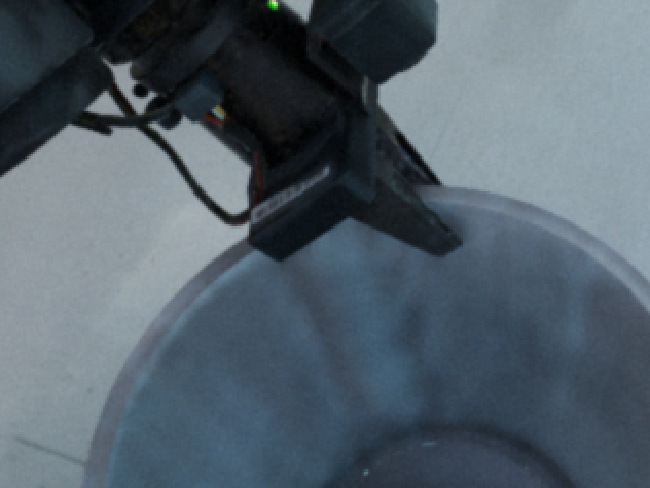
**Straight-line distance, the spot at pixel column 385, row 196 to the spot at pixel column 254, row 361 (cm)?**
11.6

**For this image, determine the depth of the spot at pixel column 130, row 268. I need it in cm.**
123.8

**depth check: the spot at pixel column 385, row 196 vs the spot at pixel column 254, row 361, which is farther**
spot at pixel column 254, row 361

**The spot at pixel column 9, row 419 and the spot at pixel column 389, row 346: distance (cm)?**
80.9

